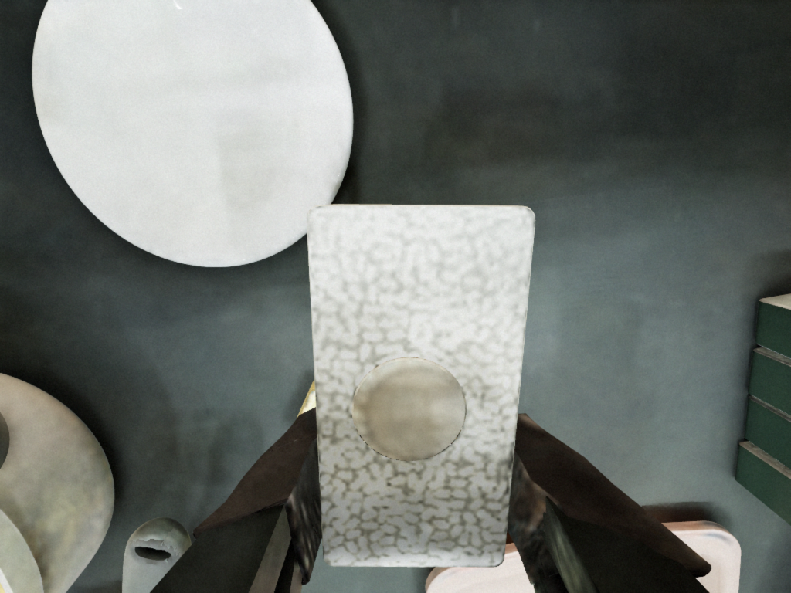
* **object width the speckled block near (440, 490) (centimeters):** 4
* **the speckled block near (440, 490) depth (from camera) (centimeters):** 7
